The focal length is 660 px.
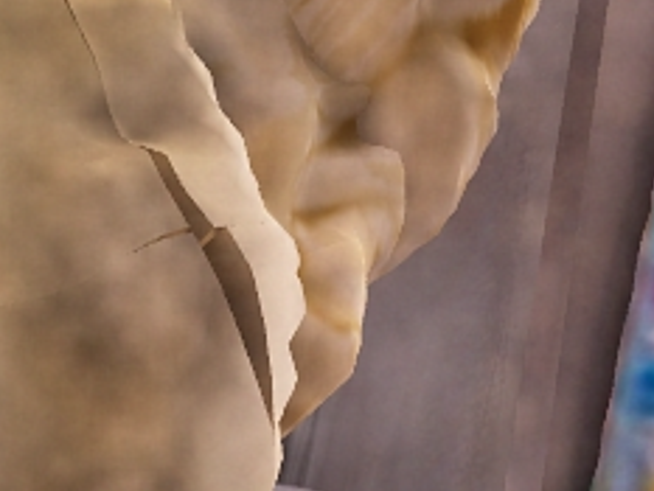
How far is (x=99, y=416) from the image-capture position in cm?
7.4

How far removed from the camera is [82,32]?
0.309 feet

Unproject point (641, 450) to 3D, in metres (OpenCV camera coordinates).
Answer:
(0.061, 0.044, 0.170)

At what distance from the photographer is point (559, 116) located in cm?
22.5

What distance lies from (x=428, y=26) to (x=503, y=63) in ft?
0.114

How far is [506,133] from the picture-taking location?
24.6 cm

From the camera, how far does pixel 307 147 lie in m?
0.129

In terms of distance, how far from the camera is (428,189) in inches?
6.08

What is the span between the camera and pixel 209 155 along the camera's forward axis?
9.3 centimetres

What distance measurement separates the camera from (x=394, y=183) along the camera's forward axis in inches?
5.69

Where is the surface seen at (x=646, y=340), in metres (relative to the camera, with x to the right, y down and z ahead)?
(0.066, 0.022, 0.181)

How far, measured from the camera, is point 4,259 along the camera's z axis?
0.074 m

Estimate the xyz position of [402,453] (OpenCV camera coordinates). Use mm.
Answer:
(18, 66, 228)
